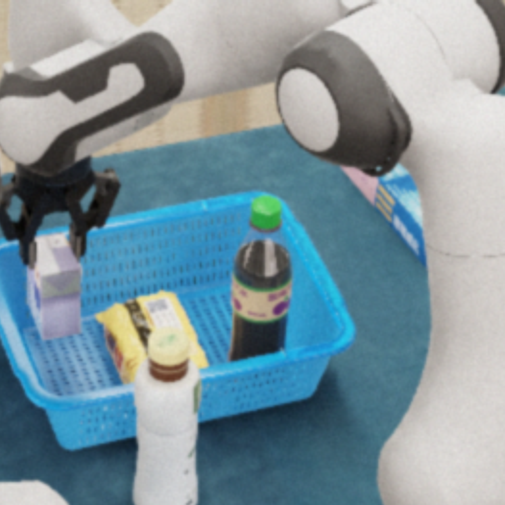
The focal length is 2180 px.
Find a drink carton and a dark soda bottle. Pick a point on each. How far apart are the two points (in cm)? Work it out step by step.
Drink carton: at (62, 312), depth ≈ 225.6 cm
Dark soda bottle: at (262, 317), depth ≈ 224.6 cm
Difference across the image ≈ 20.7 cm
Depth difference = 225.6 - 224.6 = 1.0 cm
Straight-line distance = sqrt(difference across the image^2 + depth difference^2) = sqrt(20.7^2 + 1.0^2) = 20.7 cm
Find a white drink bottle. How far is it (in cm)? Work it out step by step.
Position in the image: (175, 440)
Edges: (138, 438), (195, 439)
Span in the image = sqrt((195 - 138)^2 + (439 - 438)^2) = 57 px
Actual span ≈ 5.5 cm
Depth = focal length * actual span / span in the image = 2180 * 5.5 / 57 = 210.4 cm
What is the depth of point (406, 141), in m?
1.676
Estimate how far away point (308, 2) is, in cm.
172.5
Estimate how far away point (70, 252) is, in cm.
224.6
